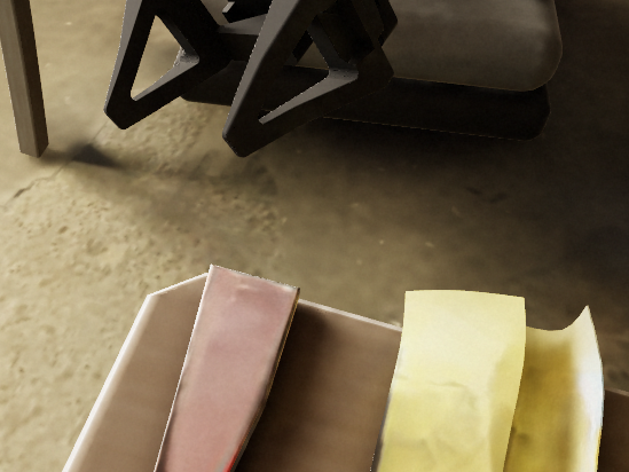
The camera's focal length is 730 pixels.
checking depth order, the small pink sanding block seen at (210,384) or the spot at pixel (102,53) nearer the camera? Answer: The small pink sanding block seen at (210,384).
what's the gap in depth from the spot at pixel (558,374) to the spot at pixel (72,163) Answer: 0.697 m.
Tell me how far into the scene the spot at pixel (613,406) sits, measured from the camera. Answer: 0.276 m.
The spot at pixel (154,120) is how far from the camera? Answer: 1.029 m.
For this image, determine the depth of the spot at pixel (505,330). Answer: 0.269 m.
Has the spot at pixel (75,32) got more than 2.5 m of space between it and the camera? Write 1 for yes and 0 for no. Answer: 0
Tell me the distance between the spot at pixel (613,406) and the small pink sanding block seen at (210,384). Answer: 0.148 m.
distance from the spot at pixel (75,32) to the spot at pixel (102,53)? Answer: 0.073 m.
